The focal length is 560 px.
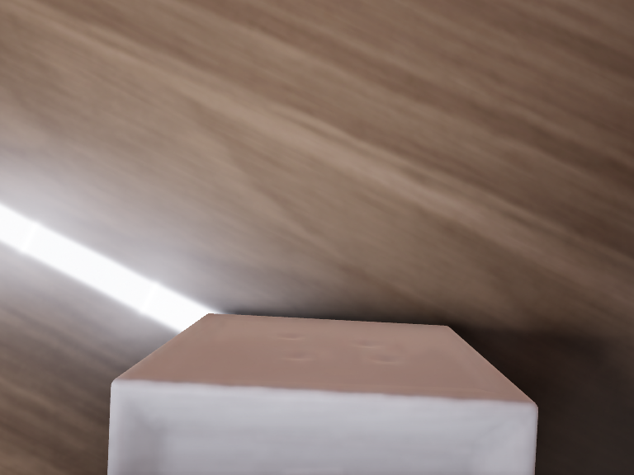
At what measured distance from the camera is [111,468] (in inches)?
2.62

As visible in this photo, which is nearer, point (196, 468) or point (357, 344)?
point (196, 468)

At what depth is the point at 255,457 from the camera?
0.224 feet

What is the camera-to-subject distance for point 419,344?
97 millimetres

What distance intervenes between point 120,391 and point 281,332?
3.9cm

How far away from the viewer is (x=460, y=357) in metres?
0.087

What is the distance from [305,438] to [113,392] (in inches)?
0.93

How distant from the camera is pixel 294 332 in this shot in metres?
0.102

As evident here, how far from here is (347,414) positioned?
0.066m

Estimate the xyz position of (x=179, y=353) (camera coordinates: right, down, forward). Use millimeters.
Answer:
(-20, 17, 81)

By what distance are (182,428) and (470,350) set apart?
0.048 meters

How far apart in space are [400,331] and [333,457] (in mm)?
43

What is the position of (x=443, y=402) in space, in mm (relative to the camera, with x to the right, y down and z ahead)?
(15, 19, 65)

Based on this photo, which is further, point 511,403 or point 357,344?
point 357,344

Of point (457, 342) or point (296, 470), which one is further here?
point (457, 342)

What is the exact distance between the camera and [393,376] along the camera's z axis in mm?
75

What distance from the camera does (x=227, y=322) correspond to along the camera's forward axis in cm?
10.8

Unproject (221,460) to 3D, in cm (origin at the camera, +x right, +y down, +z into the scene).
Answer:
(-1.2, 2.7, 6.8)

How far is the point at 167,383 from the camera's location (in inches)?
2.62
